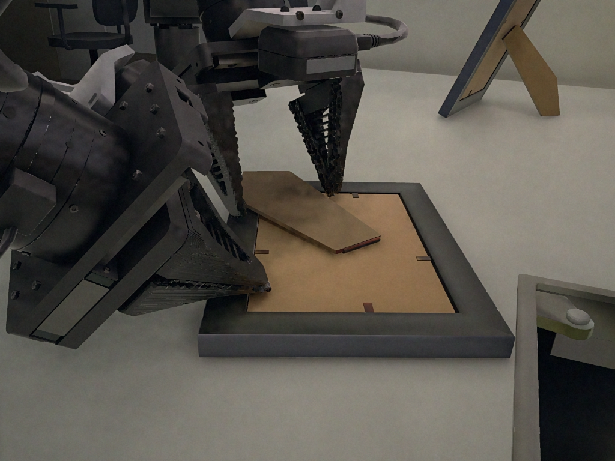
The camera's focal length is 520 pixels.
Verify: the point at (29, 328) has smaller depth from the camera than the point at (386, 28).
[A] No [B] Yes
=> B
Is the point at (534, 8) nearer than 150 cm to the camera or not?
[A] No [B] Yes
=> B
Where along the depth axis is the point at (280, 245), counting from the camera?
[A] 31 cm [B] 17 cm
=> A
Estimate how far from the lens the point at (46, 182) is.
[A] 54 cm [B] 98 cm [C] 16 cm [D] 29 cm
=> C
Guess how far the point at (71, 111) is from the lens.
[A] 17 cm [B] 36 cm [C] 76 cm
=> A
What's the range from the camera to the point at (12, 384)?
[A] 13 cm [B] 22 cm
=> B
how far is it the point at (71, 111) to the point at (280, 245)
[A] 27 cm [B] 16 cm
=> B
